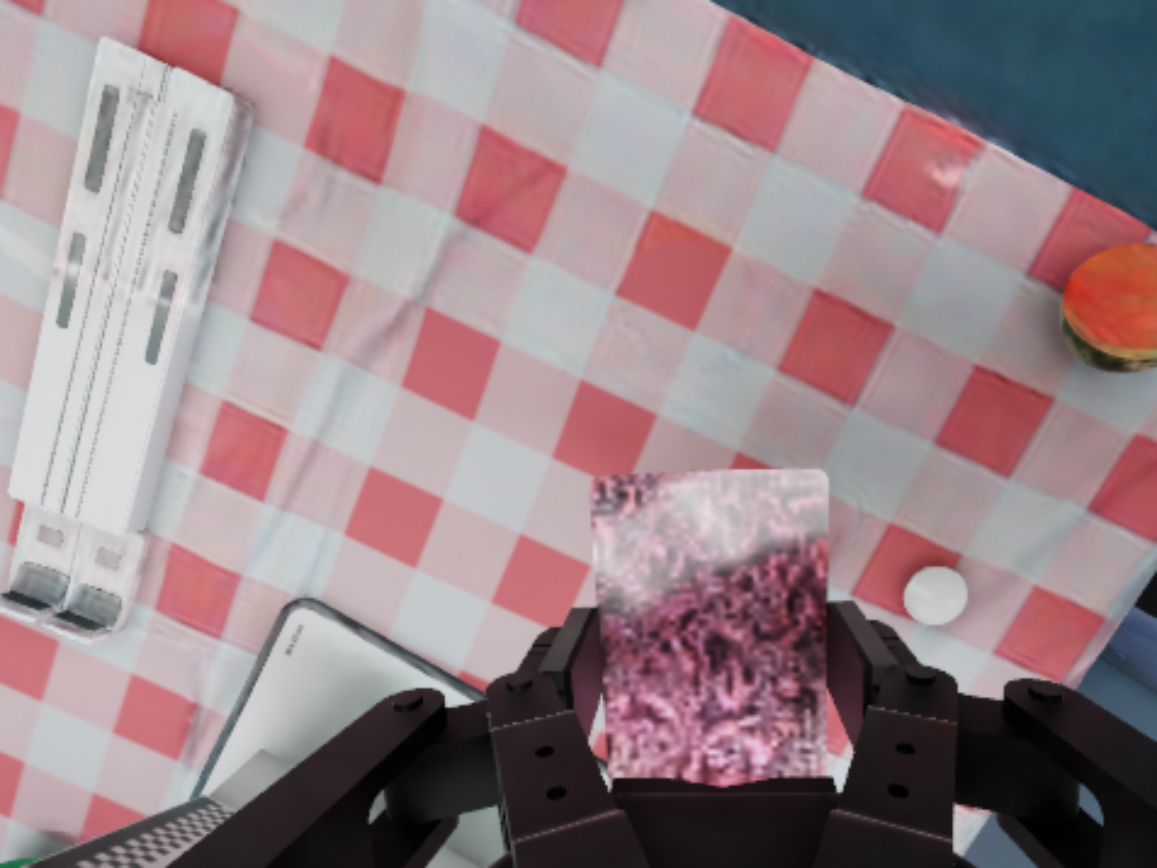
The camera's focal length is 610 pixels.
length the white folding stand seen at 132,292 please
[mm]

279

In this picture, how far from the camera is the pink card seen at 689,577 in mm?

152

